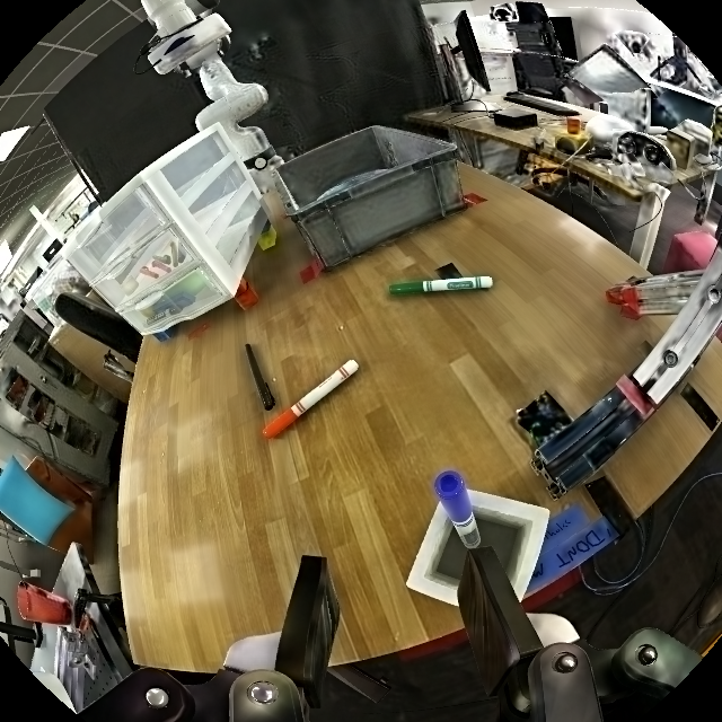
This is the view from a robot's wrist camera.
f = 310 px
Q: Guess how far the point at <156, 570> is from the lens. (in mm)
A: approx. 290 mm
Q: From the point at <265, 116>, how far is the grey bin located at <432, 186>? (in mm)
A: approx. 1077 mm
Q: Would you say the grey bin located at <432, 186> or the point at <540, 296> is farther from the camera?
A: the grey bin located at <432, 186>
